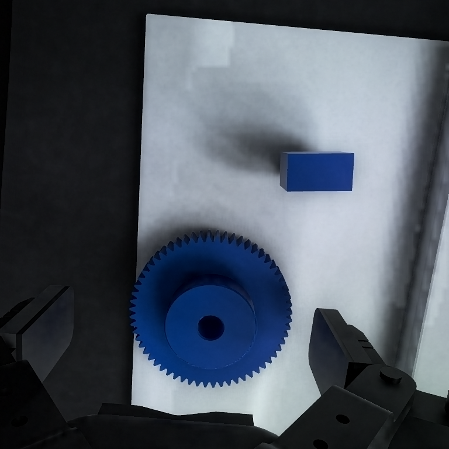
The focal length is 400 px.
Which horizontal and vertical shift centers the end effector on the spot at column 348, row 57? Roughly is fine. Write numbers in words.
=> Two inches right; four inches up.
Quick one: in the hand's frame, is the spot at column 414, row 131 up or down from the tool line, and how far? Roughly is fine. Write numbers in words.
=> Three inches up.
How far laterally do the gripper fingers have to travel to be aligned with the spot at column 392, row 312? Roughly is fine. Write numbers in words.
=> Three inches right.
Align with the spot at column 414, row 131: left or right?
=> Right.
